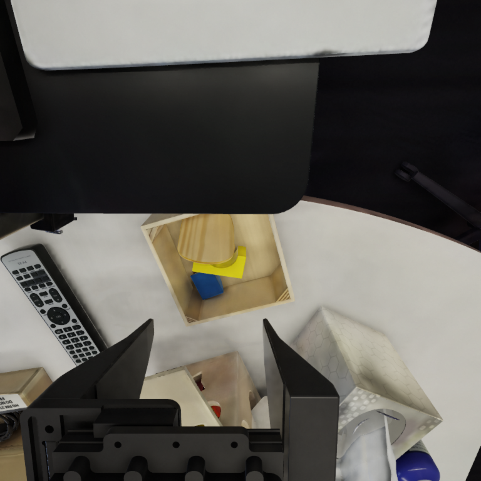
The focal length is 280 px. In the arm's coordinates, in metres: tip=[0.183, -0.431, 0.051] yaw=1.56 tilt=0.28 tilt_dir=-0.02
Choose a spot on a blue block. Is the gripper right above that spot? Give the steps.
Blue block: at (210, 286)
Going straight down, the gripper lands at: (221, 246)
Offset right in the picture ≈ -0.017 m
Offset up in the picture ≈ -0.063 m
Picture right, in the arm's axes = (cos(yaw), sin(yaw)) = (cos(1.56), sin(1.56)) = (0.011, 1.000)
Picture up, in the arm's axes = (-sin(yaw), cos(yaw)) = (-1.000, 0.011)
Move = offset right × picture right + offset up × picture up = -0.017 × (0.011, 1.000) + (-0.063) × (-1.000, 0.011) = (0.063, -0.018) m
New position = tip + move = (0.183, -0.431) + (0.063, -0.018) = (0.246, -0.449) m
Distance to move = √(0.063² + (-0.018)²) = 0.066 m
Lined up (within 0.02 m)? 0.066 ≥ 0.02, so no
